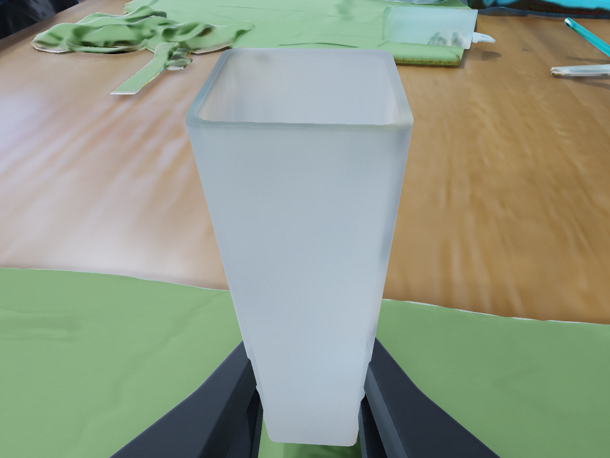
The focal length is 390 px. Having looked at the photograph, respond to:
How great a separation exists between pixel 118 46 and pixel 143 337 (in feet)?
1.295

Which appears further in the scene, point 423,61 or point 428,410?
point 423,61

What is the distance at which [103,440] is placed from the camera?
0.125m

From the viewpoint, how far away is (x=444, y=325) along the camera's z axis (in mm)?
153

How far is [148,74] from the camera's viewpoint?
365 millimetres

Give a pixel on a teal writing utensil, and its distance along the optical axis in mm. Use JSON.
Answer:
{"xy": [573, 23], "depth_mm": 458}

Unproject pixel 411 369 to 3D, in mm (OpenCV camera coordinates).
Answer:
(39, 52, 139)

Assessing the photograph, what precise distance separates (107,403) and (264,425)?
0.055 meters

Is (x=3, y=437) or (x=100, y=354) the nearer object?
(x=3, y=437)

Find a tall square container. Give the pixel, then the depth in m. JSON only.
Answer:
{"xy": [270, 196], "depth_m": 0.052}

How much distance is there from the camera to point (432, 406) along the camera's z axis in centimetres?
6.4

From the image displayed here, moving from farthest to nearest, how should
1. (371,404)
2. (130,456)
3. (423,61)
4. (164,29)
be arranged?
(164,29) → (423,61) → (371,404) → (130,456)

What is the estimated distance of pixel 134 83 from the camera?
35.1 centimetres

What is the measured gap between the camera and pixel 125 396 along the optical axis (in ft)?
0.444

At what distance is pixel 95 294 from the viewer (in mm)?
171

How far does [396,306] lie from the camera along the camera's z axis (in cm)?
16.1

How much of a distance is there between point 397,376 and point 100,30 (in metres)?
0.505

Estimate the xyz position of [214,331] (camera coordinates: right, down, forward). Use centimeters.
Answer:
(-3.6, 4.1, 15.4)

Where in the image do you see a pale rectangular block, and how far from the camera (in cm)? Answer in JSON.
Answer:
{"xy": [411, 28], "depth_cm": 40.2}
